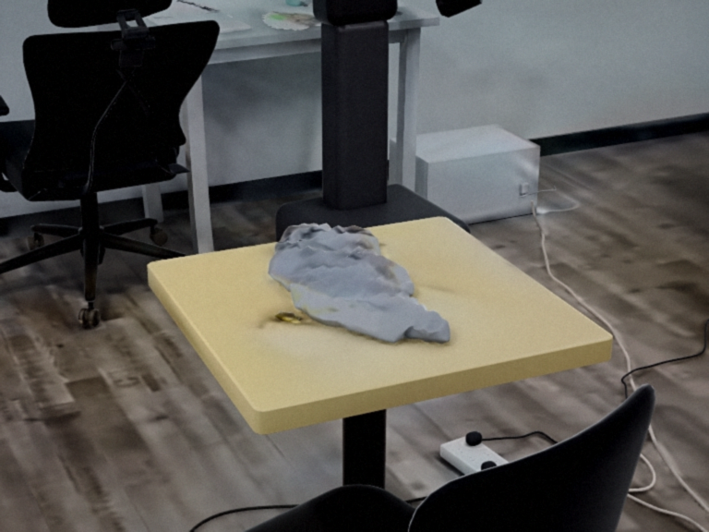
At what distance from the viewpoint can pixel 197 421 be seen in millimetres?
3277

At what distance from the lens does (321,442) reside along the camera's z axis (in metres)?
3.183

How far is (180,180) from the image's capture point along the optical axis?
15.175ft

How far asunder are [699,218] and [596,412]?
152.7 cm

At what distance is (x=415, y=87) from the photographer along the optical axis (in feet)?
13.882

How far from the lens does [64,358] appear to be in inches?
141.56

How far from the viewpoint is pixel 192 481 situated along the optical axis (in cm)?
302.0

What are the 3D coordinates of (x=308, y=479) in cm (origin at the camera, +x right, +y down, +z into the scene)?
(-10.7, 50.0, 302.8)

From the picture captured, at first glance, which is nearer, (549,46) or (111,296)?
(111,296)

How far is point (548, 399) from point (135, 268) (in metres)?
1.496

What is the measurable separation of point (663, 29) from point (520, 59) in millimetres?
690

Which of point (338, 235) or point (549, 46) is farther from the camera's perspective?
point (549, 46)

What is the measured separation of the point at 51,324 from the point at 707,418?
187.1 cm

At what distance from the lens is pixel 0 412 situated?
3.318 metres

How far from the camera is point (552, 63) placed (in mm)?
5146

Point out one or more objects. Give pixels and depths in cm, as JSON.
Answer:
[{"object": "black office chair", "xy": [117, 121], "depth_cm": 358.2}, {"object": "grey crumpled cloth", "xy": [360, 242], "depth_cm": 236.8}]

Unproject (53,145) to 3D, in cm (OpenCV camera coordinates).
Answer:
(-83.6, -33.4, 358.9)
